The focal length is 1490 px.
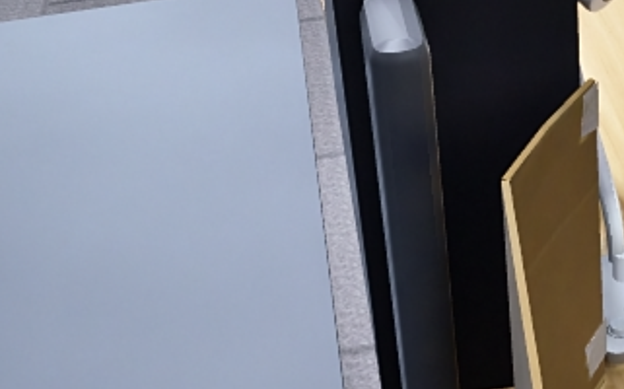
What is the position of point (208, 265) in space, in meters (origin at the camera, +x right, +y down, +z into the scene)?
(-0.080, 0.055, 1.155)

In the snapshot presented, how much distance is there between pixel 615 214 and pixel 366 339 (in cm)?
126.7

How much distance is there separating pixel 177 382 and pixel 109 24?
2.008 feet

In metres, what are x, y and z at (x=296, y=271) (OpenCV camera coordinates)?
(-0.012, 0.058, 1.133)

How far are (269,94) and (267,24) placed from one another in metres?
0.15

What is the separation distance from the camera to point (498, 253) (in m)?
0.93

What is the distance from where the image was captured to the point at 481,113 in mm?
876

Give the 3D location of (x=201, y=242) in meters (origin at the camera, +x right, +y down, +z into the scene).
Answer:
(-0.088, 0.038, 1.184)

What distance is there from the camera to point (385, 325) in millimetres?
954

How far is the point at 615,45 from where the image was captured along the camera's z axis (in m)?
1.37

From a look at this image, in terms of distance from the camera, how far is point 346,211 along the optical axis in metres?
2.58

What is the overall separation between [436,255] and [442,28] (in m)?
0.13

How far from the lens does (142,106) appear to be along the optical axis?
1.39 meters

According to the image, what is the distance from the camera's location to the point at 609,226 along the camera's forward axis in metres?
1.03

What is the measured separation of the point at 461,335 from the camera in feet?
3.15

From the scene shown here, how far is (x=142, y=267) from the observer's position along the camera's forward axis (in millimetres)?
1164
